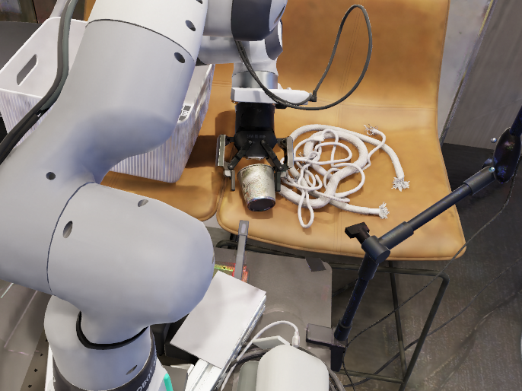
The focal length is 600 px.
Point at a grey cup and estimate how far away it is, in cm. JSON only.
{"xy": [257, 185], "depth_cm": 110.4}
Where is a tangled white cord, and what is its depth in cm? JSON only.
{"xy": [301, 189], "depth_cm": 116.3}
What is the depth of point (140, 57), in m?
0.526
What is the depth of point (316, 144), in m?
1.304
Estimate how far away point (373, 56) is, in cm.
130.8
